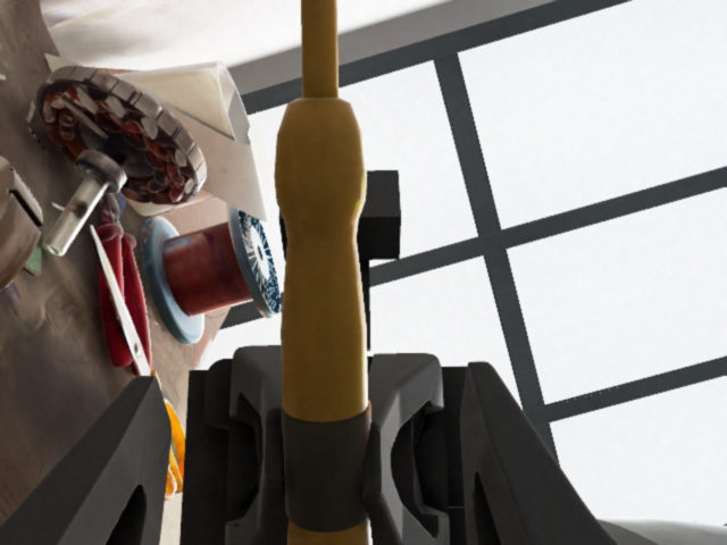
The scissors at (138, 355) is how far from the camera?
roughly 528 mm
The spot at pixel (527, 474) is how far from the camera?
roughly 79 mm
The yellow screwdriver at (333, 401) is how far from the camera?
roughly 137 mm
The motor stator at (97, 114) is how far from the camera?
roughly 473 mm
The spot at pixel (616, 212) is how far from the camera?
roughly 1831 mm
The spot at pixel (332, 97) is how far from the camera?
roughly 130 mm
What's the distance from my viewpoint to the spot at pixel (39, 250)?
roughly 459 mm
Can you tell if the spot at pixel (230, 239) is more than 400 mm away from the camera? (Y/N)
Y
